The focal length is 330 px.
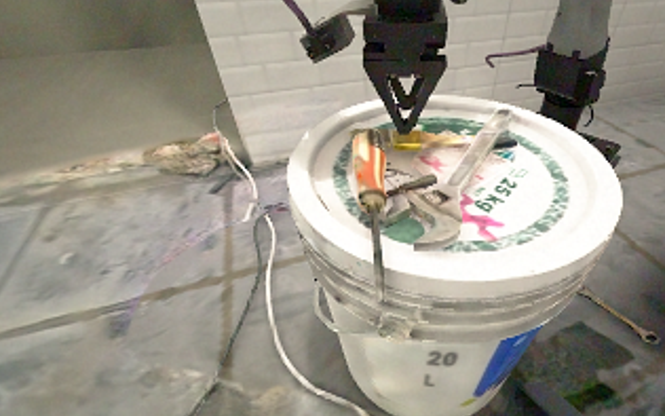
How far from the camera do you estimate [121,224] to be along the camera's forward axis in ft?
2.80

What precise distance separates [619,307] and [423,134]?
49.3cm

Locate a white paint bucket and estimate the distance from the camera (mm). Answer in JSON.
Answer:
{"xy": [414, 355], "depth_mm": 290}

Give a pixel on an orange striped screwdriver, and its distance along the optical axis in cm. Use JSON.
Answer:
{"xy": [368, 193], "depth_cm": 25.4}

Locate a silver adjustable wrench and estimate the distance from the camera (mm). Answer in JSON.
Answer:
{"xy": [452, 184], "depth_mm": 279}

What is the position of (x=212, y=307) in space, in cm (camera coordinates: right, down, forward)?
(-19.9, 17.8, 63.3)

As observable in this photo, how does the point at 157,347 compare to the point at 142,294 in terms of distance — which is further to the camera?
the point at 142,294

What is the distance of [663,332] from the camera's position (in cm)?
44.4

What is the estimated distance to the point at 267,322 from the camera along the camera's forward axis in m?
0.59

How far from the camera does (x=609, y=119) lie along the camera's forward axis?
38.97 inches

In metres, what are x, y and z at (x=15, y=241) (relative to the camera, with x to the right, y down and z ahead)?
(-0.654, 0.077, 0.853)

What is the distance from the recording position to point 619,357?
0.43m

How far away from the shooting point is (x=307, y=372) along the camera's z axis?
50.9 cm

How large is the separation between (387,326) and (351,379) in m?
0.30

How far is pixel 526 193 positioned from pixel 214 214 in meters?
0.72

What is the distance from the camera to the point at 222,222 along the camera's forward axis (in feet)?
2.67

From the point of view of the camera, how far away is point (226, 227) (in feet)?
2.63

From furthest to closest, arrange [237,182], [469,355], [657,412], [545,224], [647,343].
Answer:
[237,182] → [647,343] → [657,412] → [469,355] → [545,224]

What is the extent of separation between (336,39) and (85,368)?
61.1 centimetres

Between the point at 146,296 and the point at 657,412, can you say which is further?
the point at 146,296
